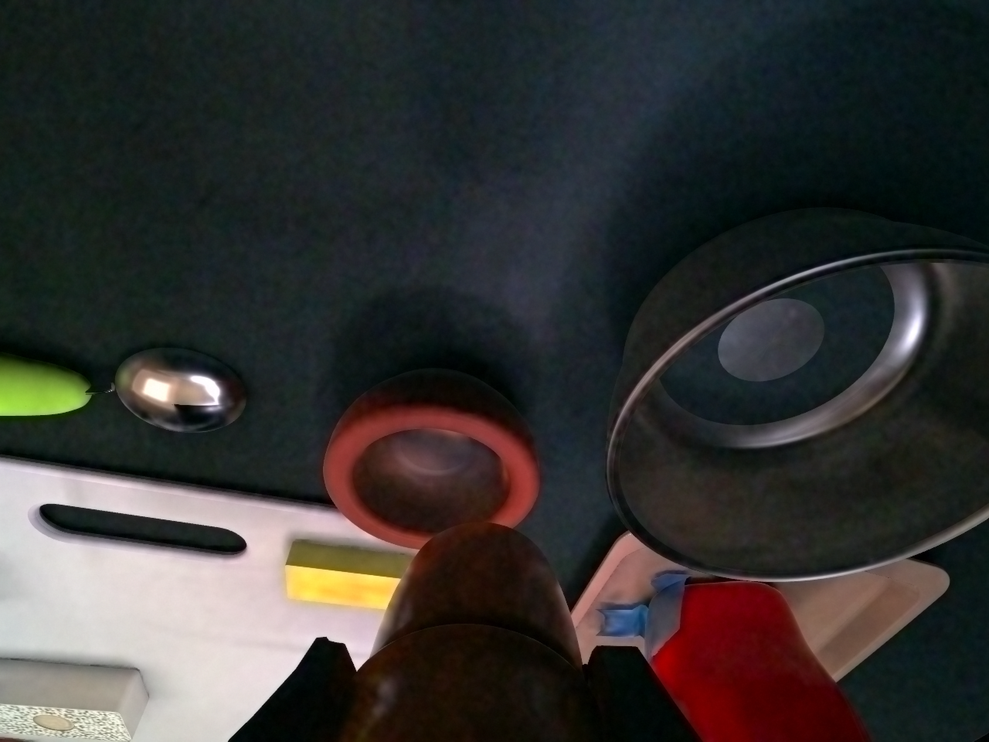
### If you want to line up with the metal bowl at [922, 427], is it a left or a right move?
Right.

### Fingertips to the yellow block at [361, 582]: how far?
16.5 centimetres.

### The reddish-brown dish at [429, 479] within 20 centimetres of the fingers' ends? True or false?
True.

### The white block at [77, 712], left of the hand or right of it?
Left.

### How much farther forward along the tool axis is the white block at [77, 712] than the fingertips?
10.9 centimetres.

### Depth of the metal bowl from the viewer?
19.6 centimetres.

